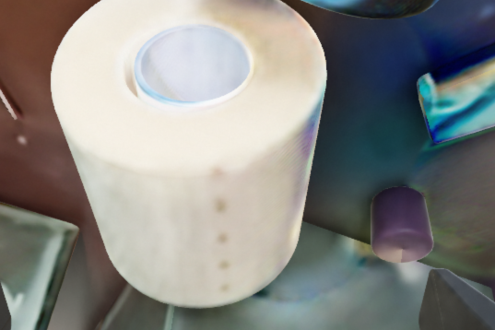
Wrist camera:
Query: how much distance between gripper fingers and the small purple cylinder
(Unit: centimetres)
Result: 9.9 cm.
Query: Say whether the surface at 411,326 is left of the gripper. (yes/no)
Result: No.
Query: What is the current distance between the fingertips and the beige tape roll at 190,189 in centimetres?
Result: 2.0 cm.
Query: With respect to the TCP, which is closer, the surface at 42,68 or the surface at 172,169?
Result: The surface at 172,169.
